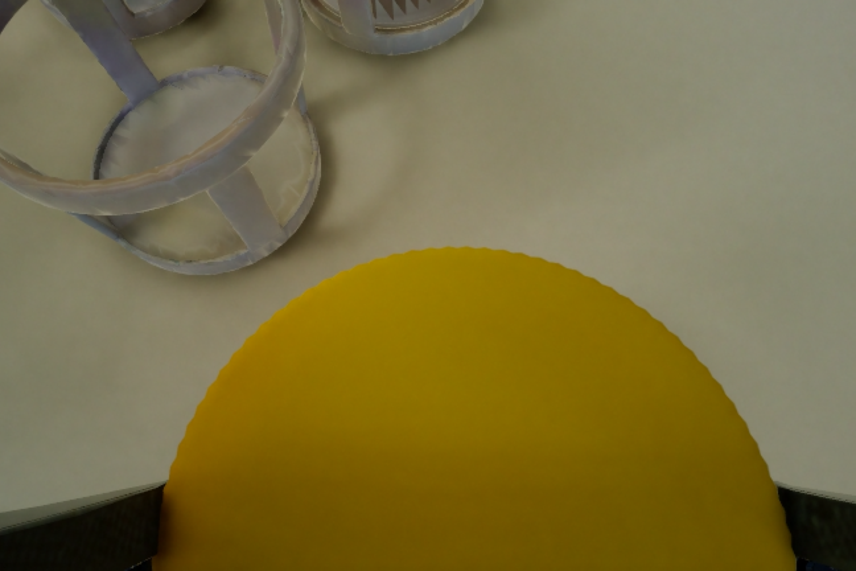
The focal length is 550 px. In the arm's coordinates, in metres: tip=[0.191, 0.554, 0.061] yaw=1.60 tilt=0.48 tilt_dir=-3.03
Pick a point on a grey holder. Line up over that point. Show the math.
Grey holder: at (172, 201)
Going straight down, the gripper lands at: (457, 515)
Offset right in the image ≈ -0.068 m
Offset up in the image ≈ 0.073 m
Image right, in the arm's axes = (cos(yaw), sin(yaw)) = (cos(1.60), sin(1.60)) = (-0.029, 1.000)
Image up, in the arm's axes = (-sin(yaw), cos(yaw)) = (-1.000, -0.029)
Move = offset right × image right + offset up × image up = -0.068 × (-0.029, 1.000) + 0.073 × (-1.000, -0.029) = (-0.071, -0.070) m
Target = tip + move = (0.191, 0.554) + (-0.071, -0.070) = (0.120, 0.484) m
Length of the move = √((-0.071)² + (-0.070)²) = 0.100 m
Lined up to begin with (within 0.02 m)? 0.100 ≥ 0.02, so no
